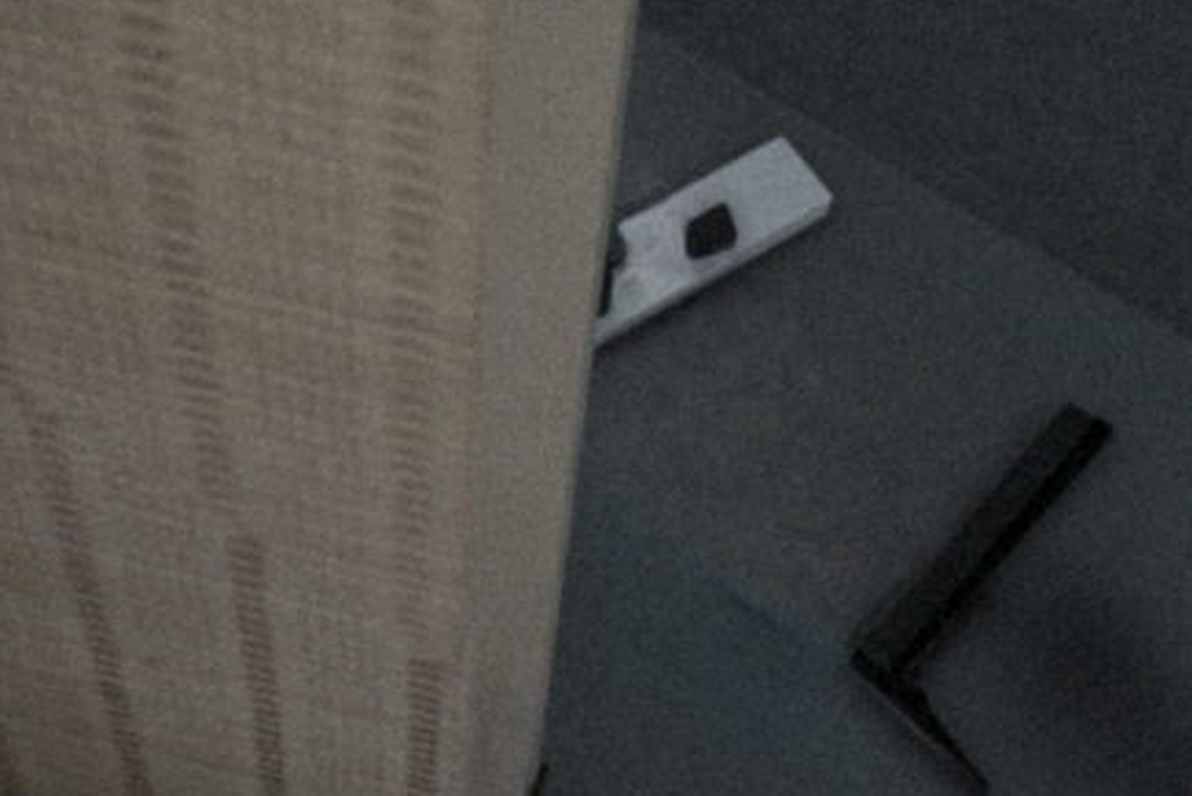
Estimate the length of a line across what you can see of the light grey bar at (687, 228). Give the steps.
Actual size ≈ 9.2 cm
Endpoints: (669, 195), (716, 278)
Size in pixels = sqrt((716 - 669)^2 + (278 - 195)^2) = 95 px
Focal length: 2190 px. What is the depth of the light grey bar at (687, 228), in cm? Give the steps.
Depth = focal length * actual size / size in pixels = 2190 * 9.2 / 95 = 212.1 cm
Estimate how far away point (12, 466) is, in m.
0.76
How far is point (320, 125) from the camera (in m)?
0.55
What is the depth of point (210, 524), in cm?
76.1
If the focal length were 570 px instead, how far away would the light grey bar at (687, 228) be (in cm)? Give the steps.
Depth = focal length * actual size / size in pixels = 570 * 9.2 / 95 = 55.2 cm
